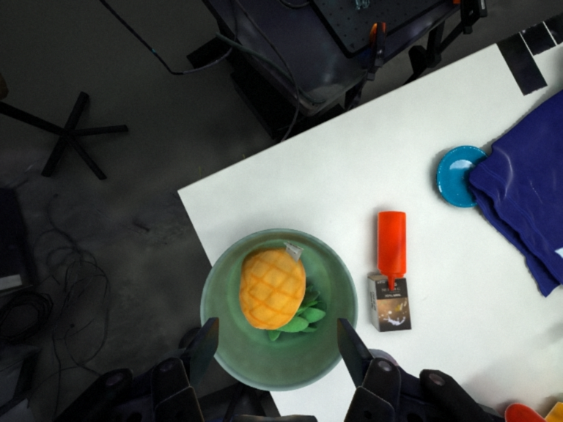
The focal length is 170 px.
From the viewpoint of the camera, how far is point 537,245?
0.264m

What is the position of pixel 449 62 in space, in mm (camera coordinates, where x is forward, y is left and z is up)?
(1119, -1132, 1004)

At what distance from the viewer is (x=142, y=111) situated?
3.464 ft

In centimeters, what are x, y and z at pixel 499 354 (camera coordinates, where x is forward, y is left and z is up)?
(26.3, -34.6, -22.9)

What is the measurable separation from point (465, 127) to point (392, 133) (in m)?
0.127

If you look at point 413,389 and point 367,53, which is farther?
point 367,53

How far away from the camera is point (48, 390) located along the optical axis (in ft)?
3.128

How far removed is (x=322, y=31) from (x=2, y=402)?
2076 millimetres

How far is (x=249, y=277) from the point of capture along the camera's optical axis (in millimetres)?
182

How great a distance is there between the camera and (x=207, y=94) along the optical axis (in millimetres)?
1071

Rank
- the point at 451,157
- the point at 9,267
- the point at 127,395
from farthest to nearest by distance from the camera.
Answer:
the point at 9,267
the point at 451,157
the point at 127,395

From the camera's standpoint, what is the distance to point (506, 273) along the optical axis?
0.270 metres

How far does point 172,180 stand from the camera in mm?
1036

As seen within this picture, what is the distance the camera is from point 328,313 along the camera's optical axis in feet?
0.691

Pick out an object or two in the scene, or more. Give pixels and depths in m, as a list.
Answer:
- red toy squeeze bottle [392, 220]: 0.237 m
- orange toy fruit [265, 307]: 0.172 m
- teal toy plate [448, 176]: 0.270 m

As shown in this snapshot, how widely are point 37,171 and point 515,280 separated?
6.759 feet

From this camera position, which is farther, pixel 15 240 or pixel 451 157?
pixel 15 240

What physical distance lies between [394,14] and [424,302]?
0.535 m
